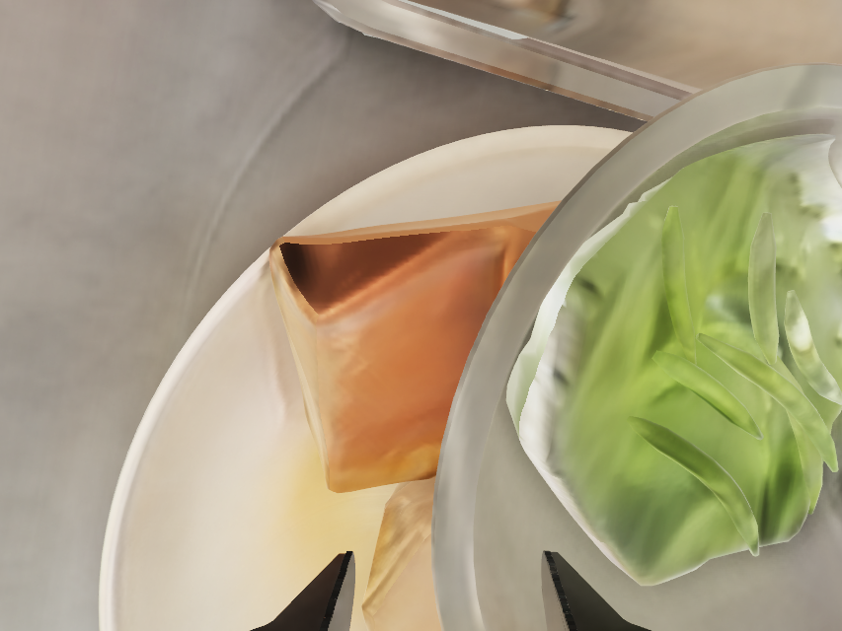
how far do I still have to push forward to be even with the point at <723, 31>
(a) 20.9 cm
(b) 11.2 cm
b
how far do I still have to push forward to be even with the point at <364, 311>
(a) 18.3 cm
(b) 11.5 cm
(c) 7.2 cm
c
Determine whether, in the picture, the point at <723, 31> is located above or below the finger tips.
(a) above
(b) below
a
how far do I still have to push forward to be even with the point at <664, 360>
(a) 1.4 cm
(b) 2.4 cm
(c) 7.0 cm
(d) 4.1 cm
c
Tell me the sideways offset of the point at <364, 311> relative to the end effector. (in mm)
left by 20 mm
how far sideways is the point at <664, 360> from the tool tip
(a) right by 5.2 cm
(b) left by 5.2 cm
a
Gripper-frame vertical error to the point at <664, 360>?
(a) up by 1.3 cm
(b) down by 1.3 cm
a
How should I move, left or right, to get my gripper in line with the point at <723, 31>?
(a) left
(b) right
b
